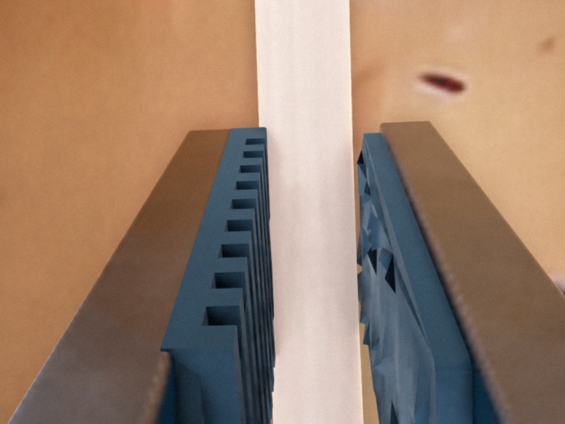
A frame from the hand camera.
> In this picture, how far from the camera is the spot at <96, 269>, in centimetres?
Somewhere near 11 centimetres.
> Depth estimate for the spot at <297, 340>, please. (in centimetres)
7 centimetres.
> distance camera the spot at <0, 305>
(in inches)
Maybe 5 inches.
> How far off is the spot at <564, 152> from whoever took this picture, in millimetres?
It's about 110 millimetres away.
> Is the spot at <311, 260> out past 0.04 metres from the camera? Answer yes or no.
Yes
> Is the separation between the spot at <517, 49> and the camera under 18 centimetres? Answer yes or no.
Yes
